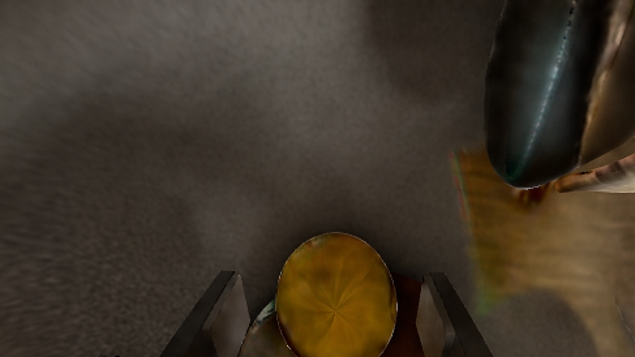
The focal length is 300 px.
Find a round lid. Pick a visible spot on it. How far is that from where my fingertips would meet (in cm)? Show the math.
Where the fingertips would meet: at (331, 302), depth: about 12.4 cm
Round lid: at (351, 314), depth: about 14.5 cm
Ahead = object depth - fingertip depth = 14.5 - 12.4 = 2.1 cm
Right of the fingertips: about 0.9 cm
Down from the fingertips: about 1.2 cm
Distance = sqrt(ahead^2 + right^2 + down^2) = sqrt(2.1^2 + 0.9^2 + 1.2^2) = 2.6 cm
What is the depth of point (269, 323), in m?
0.16
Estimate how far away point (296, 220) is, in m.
0.16
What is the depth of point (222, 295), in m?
0.10
